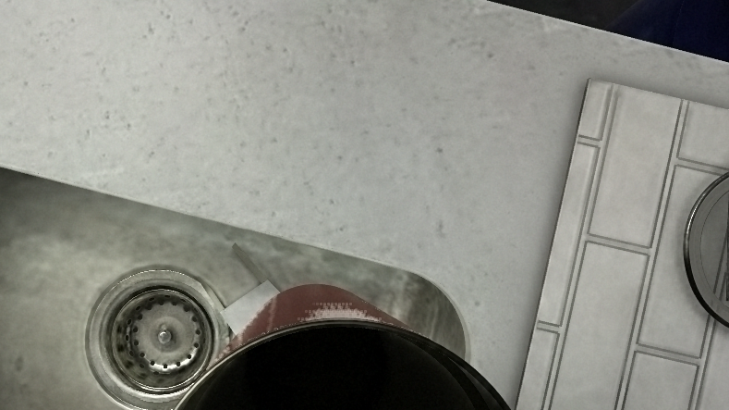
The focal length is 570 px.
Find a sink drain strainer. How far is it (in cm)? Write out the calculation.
Position in the image: (150, 351)
Edges: (110, 338), (212, 338)
Size in pixels = 212 − 110 = 102 px
True size ≈ 8.2 cm
Depth = focal length × true size ÷ size in pixels = 570 × 8.2 ÷ 102 = 45.8 cm
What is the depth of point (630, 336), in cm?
29.7
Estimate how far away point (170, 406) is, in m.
0.455
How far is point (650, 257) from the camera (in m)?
0.298
